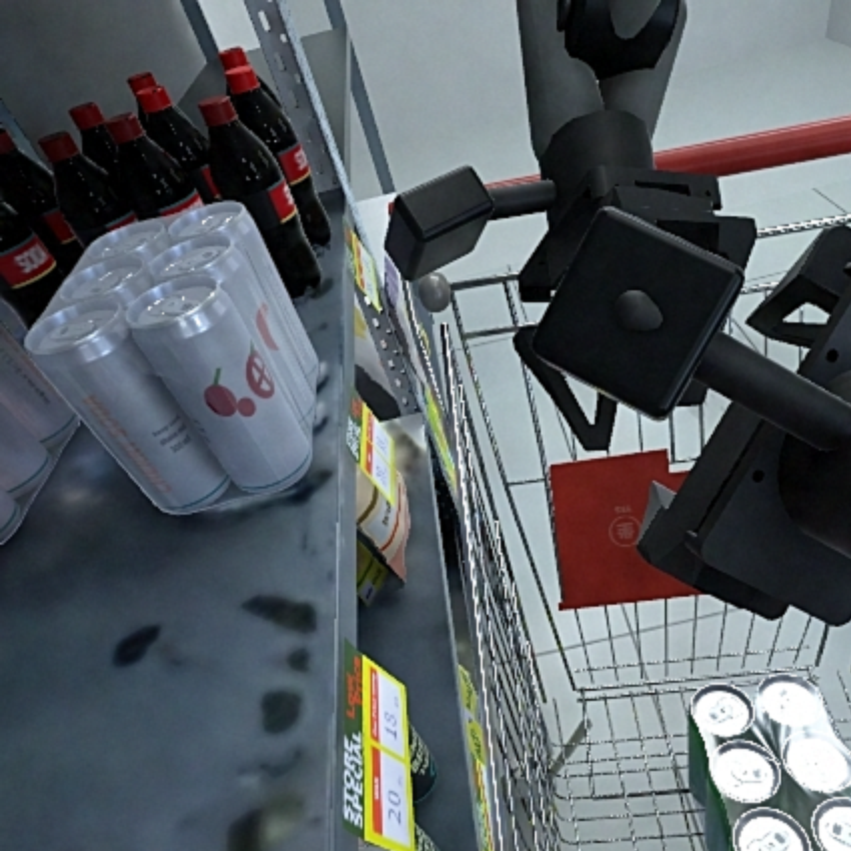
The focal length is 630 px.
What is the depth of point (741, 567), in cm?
20.1
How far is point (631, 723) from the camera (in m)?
1.186
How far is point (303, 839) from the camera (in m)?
0.279
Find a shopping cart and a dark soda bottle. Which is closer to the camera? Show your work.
Shopping cart: at (593, 551), depth ≈ 62.6 cm
Dark soda bottle: at (151, 171), depth ≈ 55.7 cm
Comparison: 55.7 < 62.6
Closer: dark soda bottle
